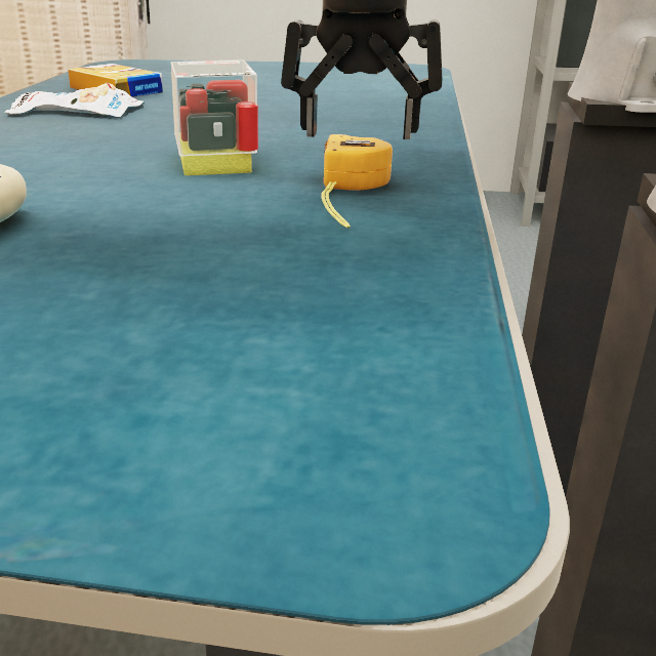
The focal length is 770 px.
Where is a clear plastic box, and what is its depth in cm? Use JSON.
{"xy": [222, 98], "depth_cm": 76.3}
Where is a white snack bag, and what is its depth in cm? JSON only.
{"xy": [41, 100], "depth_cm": 109.4}
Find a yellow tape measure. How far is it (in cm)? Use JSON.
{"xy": [352, 173], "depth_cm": 72.8}
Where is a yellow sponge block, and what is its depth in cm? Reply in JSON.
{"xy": [239, 164], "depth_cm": 79.6}
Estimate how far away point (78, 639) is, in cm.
115.9
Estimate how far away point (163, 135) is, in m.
0.957
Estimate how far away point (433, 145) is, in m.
0.899
